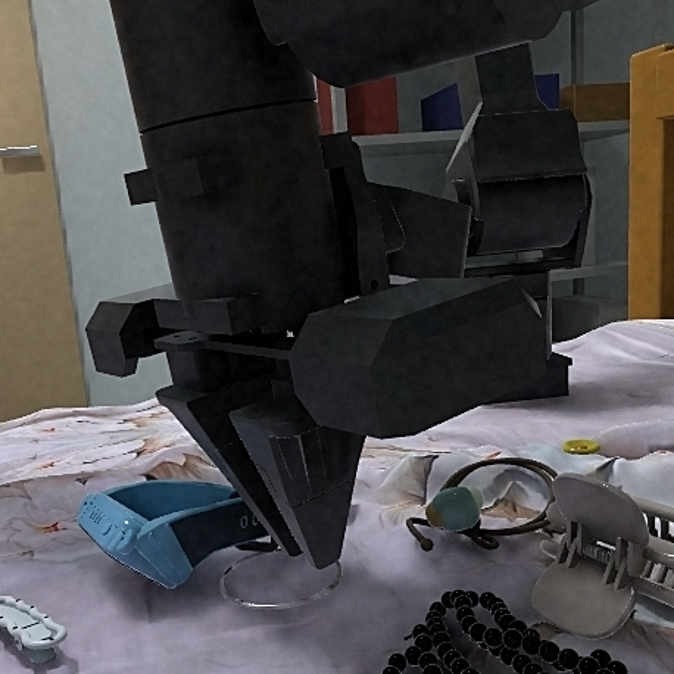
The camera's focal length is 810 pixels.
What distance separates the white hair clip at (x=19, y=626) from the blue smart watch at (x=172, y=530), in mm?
64 millimetres.
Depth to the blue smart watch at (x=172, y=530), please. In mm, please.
304 millimetres.
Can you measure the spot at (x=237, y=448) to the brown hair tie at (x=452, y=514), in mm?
98 millimetres.
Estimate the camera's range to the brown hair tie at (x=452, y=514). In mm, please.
328 millimetres.
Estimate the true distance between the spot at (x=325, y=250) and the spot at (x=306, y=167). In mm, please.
26 millimetres.
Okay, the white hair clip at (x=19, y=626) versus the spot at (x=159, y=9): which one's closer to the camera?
The spot at (x=159, y=9).
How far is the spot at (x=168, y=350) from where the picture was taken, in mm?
296 millimetres.
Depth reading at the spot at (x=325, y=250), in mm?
258 millimetres.
